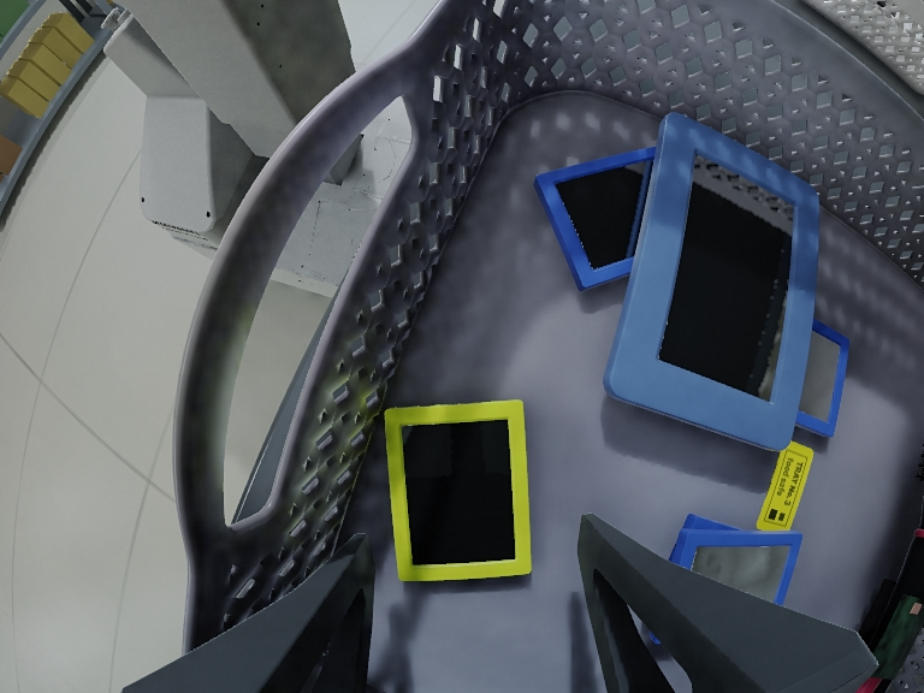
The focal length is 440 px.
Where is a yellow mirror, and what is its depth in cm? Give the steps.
Pixel: (440, 480)
Edges: (391, 495), (528, 487)
Apparent span = sqrt((528 - 391)**2 + (495 - 487)**2) = 137 px
Actual span ~ 4.0 cm
Depth = focal length * actual span / apparent span = 440 * 4.0 / 137 = 12.8 cm
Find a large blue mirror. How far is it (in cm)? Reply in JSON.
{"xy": [735, 221], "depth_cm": 12.6}
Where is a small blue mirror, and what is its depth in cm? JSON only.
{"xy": [605, 235], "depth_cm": 13.2}
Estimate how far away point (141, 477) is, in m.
0.952
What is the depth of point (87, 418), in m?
0.968
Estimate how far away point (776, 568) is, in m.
0.114
